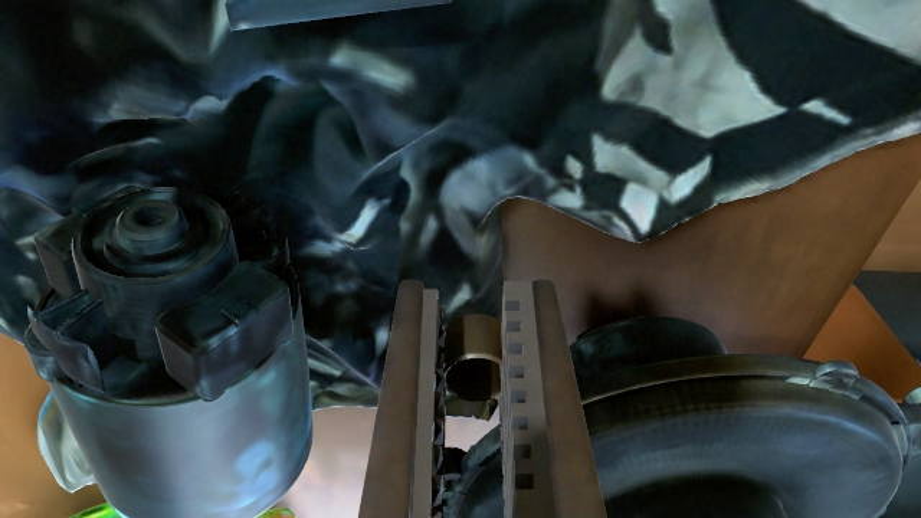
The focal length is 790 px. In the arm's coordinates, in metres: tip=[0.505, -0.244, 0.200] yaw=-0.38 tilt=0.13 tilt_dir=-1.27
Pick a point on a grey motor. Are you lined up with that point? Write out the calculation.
Grey motor: pixel (144, 402)
Spot straight below the gripper: (437, 7)
Gap right in the image ~ -0.074 m
Gap up in the image ~ -0.062 m
Image right, in the arm's axes = (cos(yaw), sin(yaw)) = (cos(-0.38), sin(-0.38)) = (0.929, -0.371)
Image up, in the arm's axes = (-sin(yaw), cos(yaw)) = (0.371, 0.929)
Move = gap right * image right + gap up * image up = -0.074 * (0.929, -0.371) + (-0.062) * (0.371, 0.929) = (-0.092, -0.030) m
New position = tip + move = (0.505, -0.244) + (-0.092, -0.030) = (0.413, -0.274) m
Length of the move = sqrt((-0.092)**2 + (-0.030)**2) = 0.097 m
Lined up (within 0.02 m)? 0.097 >= 0.02, so no
